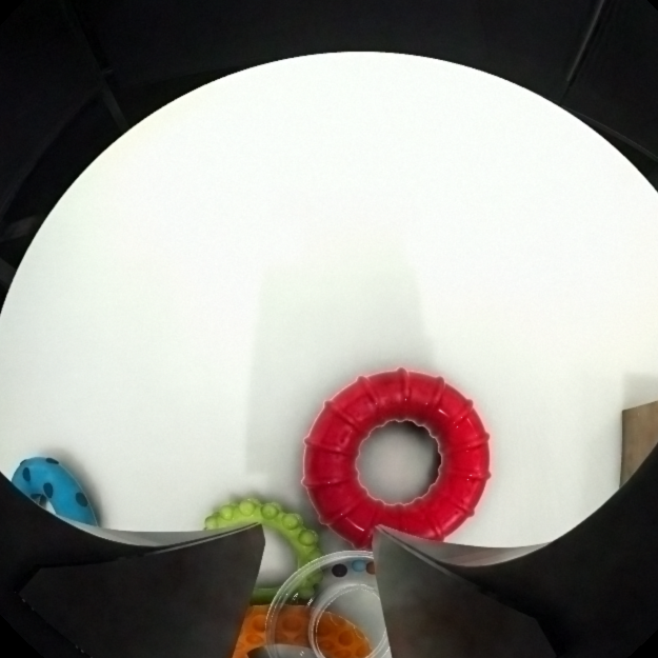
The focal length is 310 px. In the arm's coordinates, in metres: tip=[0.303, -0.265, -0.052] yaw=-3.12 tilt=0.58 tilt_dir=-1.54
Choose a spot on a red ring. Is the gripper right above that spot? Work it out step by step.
Red ring: pixel (386, 395)
Where the gripper would land: (322, 513)
Gap right in the picture ≈ 0.029 m
Gap up in the picture ≈ 0.055 m
Picture right, in the arm's axes = (cos(yaw), sin(yaw)) = (cos(-3.12), sin(-3.12)) = (-1.000, -0.022)
Picture up, in the arm's axes = (-sin(yaw), cos(yaw)) = (0.022, -1.000)
Move = gap right * picture right + gap up * picture up = 0.029 * (-1.000, -0.022) + 0.055 * (0.022, -1.000) = (-0.028, -0.056) m
Target = tip + move = (0.303, -0.265) + (-0.028, -0.056) = (0.275, -0.321) m
Length of the move = sqrt((-0.028)^2 + (-0.056)^2) = 0.063 m
Lined up (within 0.02 m)? 0.063 >= 0.02, so no
